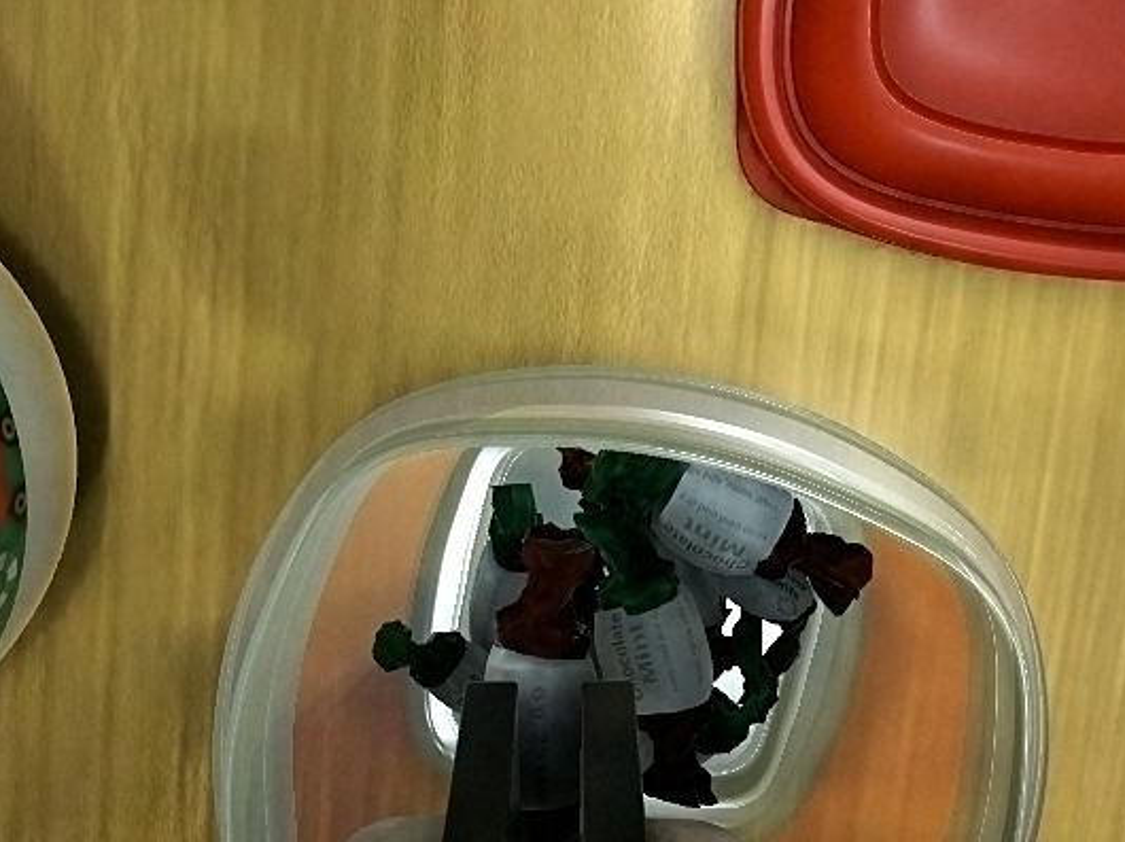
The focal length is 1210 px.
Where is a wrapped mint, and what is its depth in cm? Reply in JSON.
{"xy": [642, 645], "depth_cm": 21.5}
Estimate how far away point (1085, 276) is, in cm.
21.0
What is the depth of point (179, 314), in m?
0.24
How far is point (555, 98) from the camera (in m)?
0.23
